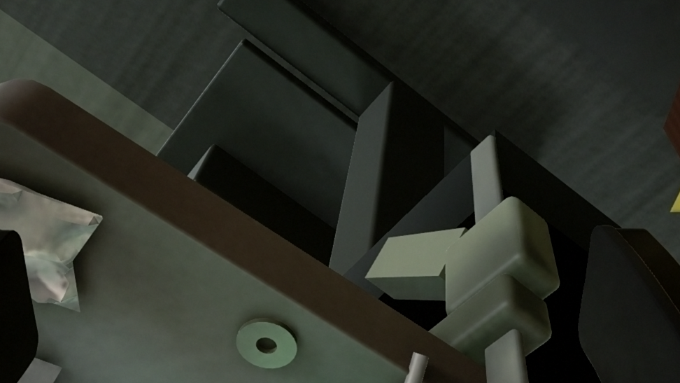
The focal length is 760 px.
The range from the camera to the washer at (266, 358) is 25.1cm.
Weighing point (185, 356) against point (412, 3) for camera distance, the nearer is point (185, 356).
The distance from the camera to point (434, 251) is 34.3cm.
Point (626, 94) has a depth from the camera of 105.9cm.
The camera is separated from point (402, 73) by 108.2cm.
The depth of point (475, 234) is 31.6cm.
